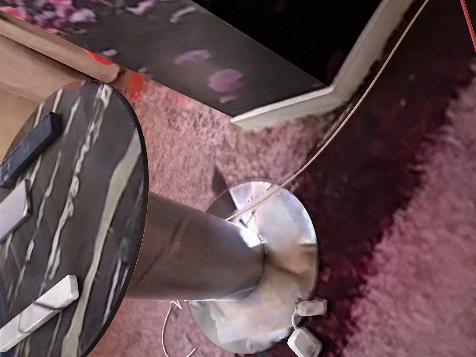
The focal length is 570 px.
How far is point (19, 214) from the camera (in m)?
0.99
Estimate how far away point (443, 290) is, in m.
0.99
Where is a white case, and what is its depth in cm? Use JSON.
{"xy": [19, 207], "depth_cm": 99.6}
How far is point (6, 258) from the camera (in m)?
1.00
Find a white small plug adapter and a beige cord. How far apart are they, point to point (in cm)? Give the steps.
White small plug adapter: at (305, 345), depth ~ 112.1 cm
Beige cord: at (404, 34), depth ~ 115.5 cm
Gap across the image ~ 65.3 cm
Depth gap = 115.5 - 112.1 = 3.4 cm
Total distance = sqrt(gap across the image**2 + depth gap**2) = sqrt(65.3**2 + 3.4**2) = 65.4 cm
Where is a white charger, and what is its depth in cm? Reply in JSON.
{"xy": [303, 307], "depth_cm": 114.8}
